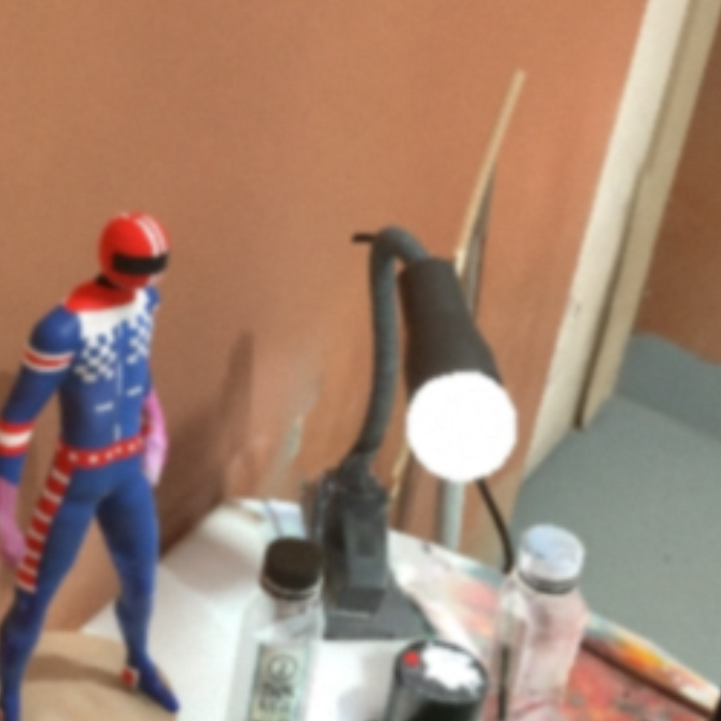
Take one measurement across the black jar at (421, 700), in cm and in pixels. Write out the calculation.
True size ≈ 6.0 cm
Opposite edges: (386, 692), (481, 716)
Size in the image = √((481 − 386)² + (716 − 692)²) = 98 px
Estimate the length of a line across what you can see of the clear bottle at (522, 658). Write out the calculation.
True size ≈ 5.1 cm
Opposite edges: (487, 651), (568, 669)
Size in the image = √((568 − 487)² + (669 − 651)²) = 83 px
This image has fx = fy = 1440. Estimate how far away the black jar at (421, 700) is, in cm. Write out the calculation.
Depth = focal length × true size ÷ size in the image = 1440 × 6.0 ÷ 98 = 88.2 cm
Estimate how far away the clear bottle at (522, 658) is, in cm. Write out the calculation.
Depth = focal length × true size ÷ size in the image = 1440 × 5.1 ÷ 83 = 88.5 cm
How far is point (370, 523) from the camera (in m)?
1.02
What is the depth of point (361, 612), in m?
1.00
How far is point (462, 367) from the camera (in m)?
0.87
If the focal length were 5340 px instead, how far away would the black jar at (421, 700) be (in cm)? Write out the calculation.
Depth = focal length × true size ÷ size in the image = 5340 × 6.0 ÷ 98 = 326.9 cm
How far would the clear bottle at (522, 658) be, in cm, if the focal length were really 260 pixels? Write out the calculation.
Depth = focal length × true size ÷ size in the image = 260 × 5.1 ÷ 83 = 16.0 cm
